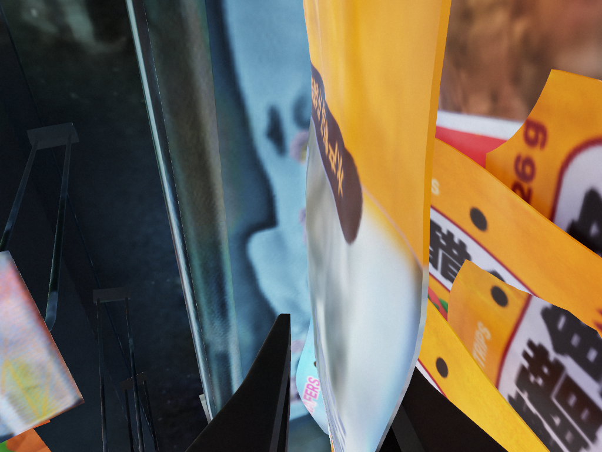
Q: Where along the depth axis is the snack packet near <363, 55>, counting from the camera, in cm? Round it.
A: ~4 cm
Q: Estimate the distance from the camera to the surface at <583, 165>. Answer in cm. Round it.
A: ~7 cm
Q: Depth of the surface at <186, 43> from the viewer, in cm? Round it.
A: ~14 cm
